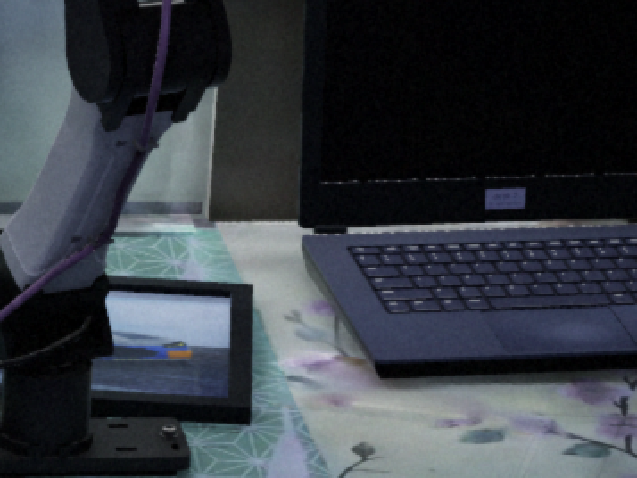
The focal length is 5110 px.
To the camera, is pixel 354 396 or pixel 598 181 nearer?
pixel 354 396

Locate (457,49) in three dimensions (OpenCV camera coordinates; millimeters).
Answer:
(107, -145, 3912)

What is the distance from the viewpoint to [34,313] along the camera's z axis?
349.0 centimetres

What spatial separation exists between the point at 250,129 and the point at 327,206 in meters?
0.107

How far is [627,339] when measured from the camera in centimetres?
378.2

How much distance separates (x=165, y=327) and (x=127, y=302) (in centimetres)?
5.4

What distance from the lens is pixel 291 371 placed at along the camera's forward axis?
3.734 m

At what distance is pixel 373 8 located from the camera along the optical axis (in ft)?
12.749

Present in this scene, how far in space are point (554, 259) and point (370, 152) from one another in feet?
0.534

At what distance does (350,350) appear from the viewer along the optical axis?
12.403ft

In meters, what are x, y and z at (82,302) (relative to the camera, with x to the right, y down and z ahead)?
(-0.162, 0.043, 3.503)

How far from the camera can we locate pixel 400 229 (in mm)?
4023

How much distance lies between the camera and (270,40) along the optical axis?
12.980 feet

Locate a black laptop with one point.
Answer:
(427,115)

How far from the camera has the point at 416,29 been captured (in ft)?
12.792

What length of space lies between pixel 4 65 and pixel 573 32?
439 mm

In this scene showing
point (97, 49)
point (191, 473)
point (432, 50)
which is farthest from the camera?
point (432, 50)
